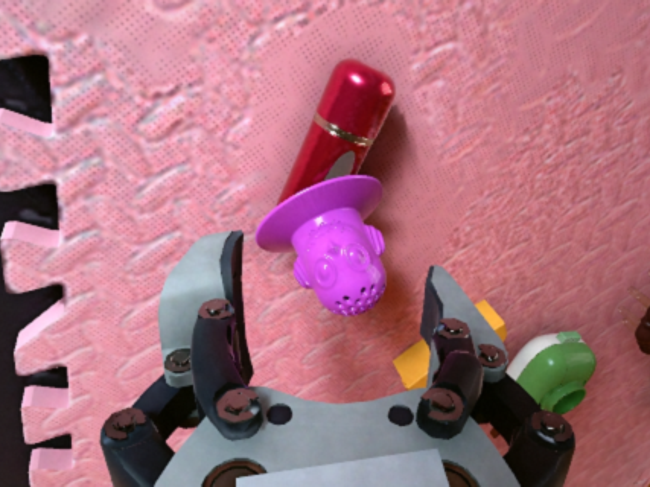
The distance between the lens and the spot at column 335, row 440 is 105mm.
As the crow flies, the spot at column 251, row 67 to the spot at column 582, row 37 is 149mm.
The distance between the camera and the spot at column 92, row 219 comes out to 206mm.
